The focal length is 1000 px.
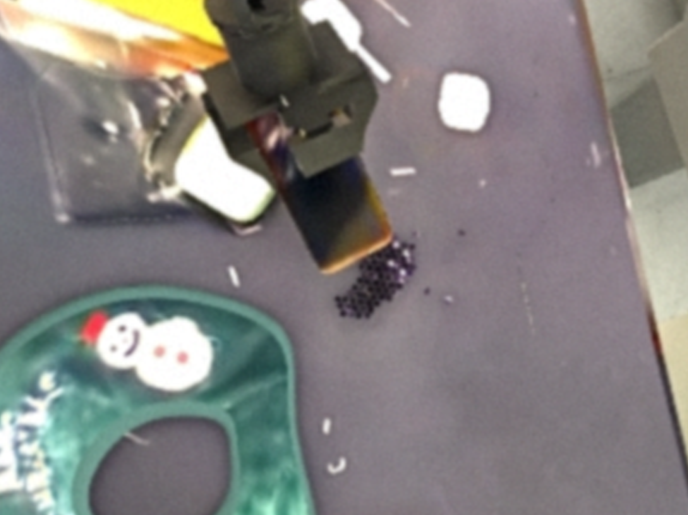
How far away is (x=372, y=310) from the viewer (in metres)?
0.872

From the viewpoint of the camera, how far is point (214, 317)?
86.3 cm

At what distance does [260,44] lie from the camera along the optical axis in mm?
672

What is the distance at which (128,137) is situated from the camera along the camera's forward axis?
87.4 centimetres

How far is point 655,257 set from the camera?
4.383 feet

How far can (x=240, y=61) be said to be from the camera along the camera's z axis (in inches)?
27.13

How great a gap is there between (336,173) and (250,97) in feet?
0.371

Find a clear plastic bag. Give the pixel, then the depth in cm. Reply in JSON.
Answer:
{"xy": [101, 99], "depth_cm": 87.6}

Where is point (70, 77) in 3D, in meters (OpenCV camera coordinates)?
(-0.223, -0.150, 0.876)

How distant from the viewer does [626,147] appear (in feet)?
4.278

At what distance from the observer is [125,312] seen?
861 millimetres

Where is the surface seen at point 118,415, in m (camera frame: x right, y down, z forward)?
(-0.179, 0.128, 0.851)

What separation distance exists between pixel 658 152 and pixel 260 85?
0.674 m
